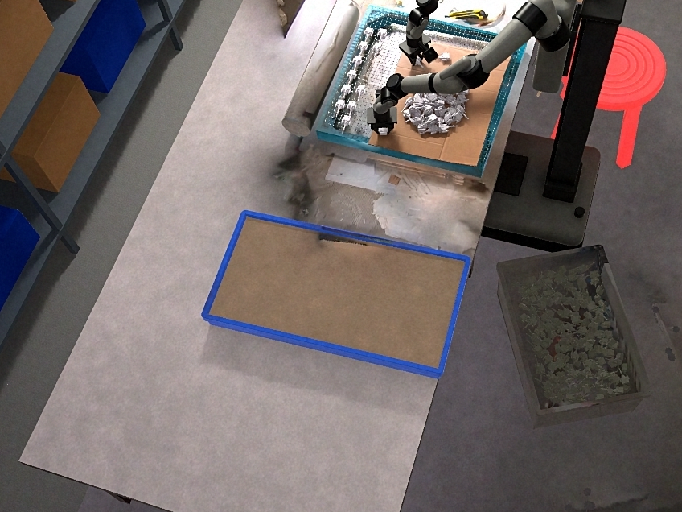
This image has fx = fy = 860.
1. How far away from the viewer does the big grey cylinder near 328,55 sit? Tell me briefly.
About 3.13 m from the camera.
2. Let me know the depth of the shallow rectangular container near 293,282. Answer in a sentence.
I'd estimate 2.76 m.
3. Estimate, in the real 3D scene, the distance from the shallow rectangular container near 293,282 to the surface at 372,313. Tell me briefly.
roughly 0.28 m
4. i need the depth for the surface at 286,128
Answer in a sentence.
Its depth is about 3.08 m.
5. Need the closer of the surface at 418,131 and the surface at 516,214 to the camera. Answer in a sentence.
The surface at 418,131 is closer to the camera.
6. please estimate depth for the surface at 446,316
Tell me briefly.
Around 2.65 m.
